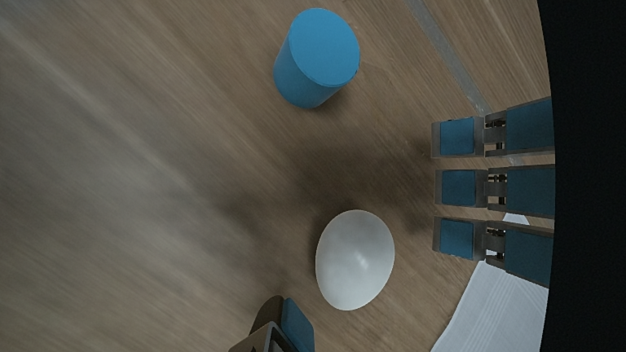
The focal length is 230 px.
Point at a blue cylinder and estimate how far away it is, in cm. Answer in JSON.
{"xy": [307, 69], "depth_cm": 11.7}
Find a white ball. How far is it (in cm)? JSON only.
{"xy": [350, 274], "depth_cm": 11.9}
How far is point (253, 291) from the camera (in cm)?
14.0
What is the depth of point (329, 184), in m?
0.164
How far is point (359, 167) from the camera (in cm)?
17.4
